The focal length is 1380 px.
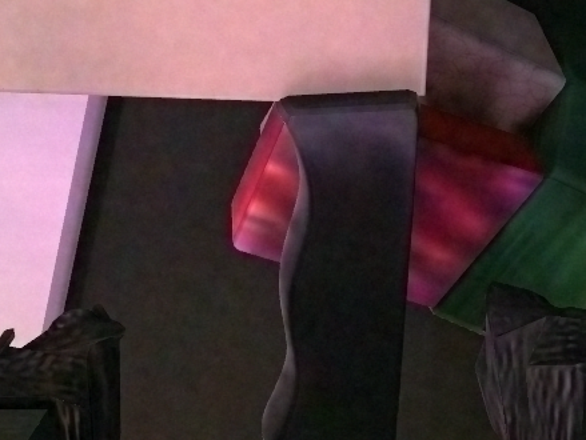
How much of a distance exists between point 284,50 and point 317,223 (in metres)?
0.020

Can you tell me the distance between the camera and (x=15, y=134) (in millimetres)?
209

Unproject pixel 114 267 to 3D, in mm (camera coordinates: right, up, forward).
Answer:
(-30, -8, 231)

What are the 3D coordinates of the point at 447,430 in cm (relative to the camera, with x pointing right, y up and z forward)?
(2.9, -3.9, 25.4)

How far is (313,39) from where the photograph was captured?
0.143 m

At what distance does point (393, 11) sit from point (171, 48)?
0.023 m

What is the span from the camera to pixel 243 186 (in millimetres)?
190

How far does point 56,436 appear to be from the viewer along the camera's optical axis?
0.385 feet

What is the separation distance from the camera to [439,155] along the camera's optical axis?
7.10 inches

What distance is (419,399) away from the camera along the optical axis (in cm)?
25.0

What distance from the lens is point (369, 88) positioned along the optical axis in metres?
0.147

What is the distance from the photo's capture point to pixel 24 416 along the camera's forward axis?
0.114 m

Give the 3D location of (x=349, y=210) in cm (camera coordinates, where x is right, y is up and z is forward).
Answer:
(0.6, 0.1, 15.0)

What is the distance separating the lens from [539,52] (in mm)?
194
